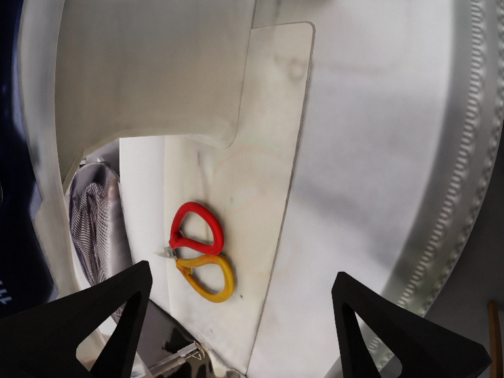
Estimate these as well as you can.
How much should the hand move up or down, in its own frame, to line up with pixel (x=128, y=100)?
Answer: 7.9 cm up
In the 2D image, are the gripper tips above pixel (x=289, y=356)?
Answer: yes
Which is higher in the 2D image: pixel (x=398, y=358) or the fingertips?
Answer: the fingertips
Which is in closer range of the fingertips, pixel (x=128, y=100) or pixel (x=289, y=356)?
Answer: pixel (x=128, y=100)
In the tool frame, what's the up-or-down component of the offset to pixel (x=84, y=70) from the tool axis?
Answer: 9.9 cm up
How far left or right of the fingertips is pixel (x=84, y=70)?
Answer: 8.0 cm left
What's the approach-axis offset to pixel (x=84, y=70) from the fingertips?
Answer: 2.8 cm
